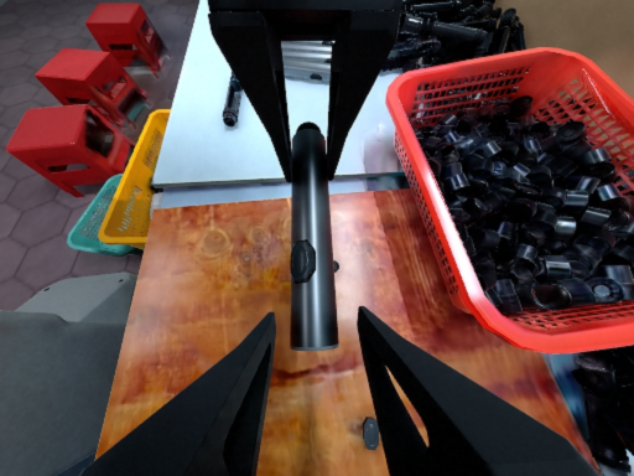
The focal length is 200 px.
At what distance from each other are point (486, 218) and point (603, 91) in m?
0.200

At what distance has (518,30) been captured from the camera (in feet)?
1.369

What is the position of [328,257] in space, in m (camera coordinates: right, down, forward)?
(0.007, 0.011, 0.114)

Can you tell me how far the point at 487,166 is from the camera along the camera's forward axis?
235mm

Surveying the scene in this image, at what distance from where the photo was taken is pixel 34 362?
21.9cm

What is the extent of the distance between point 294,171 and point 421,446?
0.146 meters

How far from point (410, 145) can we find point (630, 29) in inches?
17.25

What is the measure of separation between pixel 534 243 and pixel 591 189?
0.294ft

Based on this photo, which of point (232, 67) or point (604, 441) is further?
point (604, 441)

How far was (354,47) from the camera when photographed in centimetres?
8.0

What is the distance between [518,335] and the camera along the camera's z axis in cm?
15.0

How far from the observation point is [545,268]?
22.1 centimetres

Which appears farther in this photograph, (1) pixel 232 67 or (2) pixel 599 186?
(2) pixel 599 186

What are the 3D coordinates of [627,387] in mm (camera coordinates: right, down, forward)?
(334, 161, 217)

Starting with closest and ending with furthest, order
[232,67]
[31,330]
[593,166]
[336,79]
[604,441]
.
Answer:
[232,67] < [336,79] < [604,441] < [31,330] < [593,166]

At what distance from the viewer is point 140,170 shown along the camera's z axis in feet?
2.510

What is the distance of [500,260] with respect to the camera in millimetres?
238

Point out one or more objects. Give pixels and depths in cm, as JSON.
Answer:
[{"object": "black plastic tube", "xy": [472, 36], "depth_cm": 36.5}, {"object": "yellow crate", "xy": [138, 161], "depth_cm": 75.6}, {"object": "red basket", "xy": [617, 104], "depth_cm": 22.9}]
